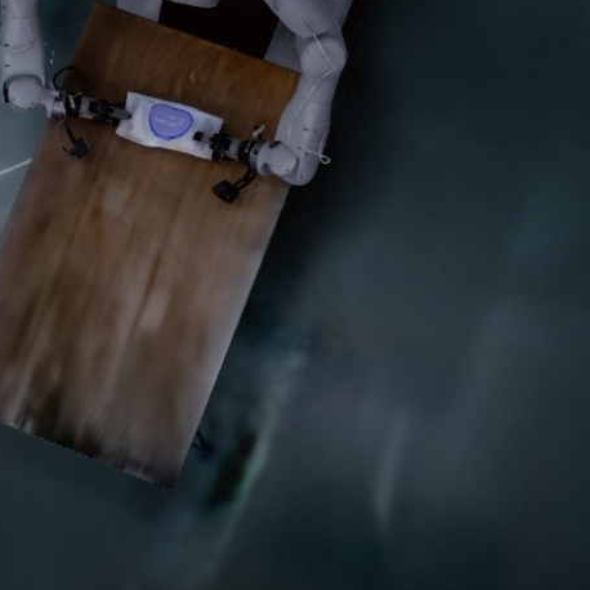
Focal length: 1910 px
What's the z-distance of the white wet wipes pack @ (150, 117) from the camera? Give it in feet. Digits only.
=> 14.5
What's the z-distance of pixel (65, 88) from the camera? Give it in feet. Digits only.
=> 14.5
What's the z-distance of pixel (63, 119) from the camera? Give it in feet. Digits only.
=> 14.5
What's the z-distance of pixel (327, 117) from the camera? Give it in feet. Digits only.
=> 13.8
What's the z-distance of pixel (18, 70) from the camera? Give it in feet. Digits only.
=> 14.3
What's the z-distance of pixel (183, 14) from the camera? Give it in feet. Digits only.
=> 16.5
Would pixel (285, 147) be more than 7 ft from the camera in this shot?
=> Yes
